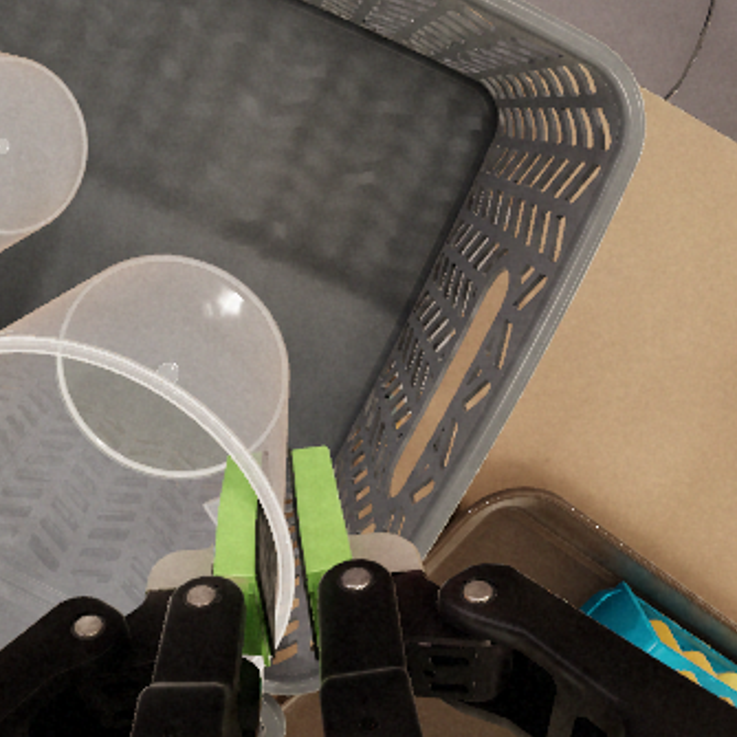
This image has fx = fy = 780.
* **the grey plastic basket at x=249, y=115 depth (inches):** 12.0
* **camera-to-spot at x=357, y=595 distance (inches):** 4.7
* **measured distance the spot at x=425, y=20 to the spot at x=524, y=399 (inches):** 7.2
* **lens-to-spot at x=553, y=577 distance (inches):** 15.1
